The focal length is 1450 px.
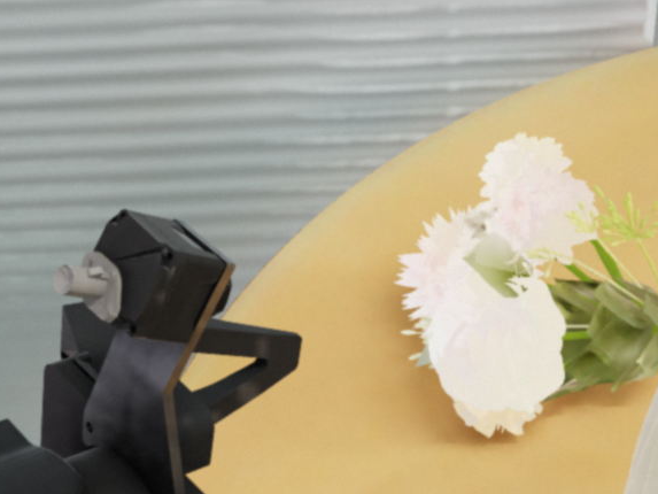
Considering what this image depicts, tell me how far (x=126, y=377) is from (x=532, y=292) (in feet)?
1.113

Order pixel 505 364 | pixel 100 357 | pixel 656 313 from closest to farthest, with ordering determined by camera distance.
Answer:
pixel 100 357 → pixel 505 364 → pixel 656 313

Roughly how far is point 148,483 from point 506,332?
314mm

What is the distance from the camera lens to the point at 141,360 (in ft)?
1.277

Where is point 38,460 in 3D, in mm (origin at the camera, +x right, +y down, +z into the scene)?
(-78, 57, 396)

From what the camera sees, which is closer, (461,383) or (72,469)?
(72,469)

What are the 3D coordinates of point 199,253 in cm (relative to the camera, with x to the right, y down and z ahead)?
(-3.3, 0.2, 37.0)

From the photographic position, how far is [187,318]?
37.6 centimetres

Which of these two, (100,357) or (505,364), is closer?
(100,357)

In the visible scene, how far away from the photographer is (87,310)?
0.462m

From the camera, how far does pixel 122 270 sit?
14.53 inches

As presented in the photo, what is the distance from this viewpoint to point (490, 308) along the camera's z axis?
0.685 meters

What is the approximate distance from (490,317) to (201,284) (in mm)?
334

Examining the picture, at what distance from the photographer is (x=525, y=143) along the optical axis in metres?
0.727

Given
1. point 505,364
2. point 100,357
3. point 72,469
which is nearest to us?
point 72,469

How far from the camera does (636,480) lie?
0.505 m

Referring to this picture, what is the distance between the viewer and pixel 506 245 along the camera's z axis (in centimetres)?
69.9

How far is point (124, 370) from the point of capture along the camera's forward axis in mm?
396

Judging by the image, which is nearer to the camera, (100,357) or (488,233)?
(100,357)

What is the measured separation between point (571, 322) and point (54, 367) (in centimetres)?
38.8

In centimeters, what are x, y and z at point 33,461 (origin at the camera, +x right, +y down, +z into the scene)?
(-7.9, 5.8, 39.6)
